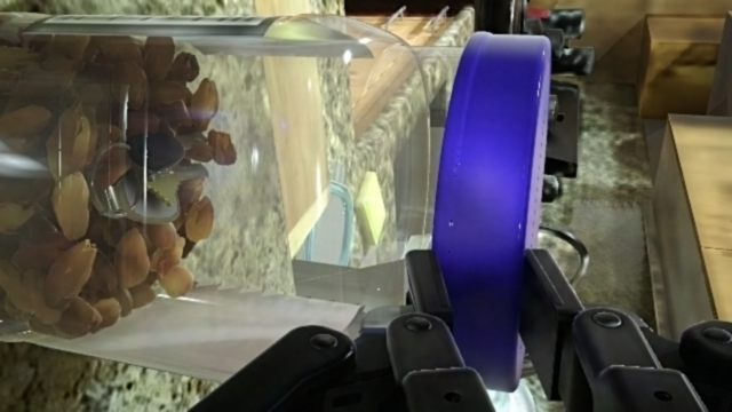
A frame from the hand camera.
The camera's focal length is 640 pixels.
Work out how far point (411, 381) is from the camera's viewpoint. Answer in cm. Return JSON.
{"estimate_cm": 9.9}
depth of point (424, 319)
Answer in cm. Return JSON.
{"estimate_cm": 12.5}
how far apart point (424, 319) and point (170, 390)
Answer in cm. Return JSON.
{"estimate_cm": 27.4}
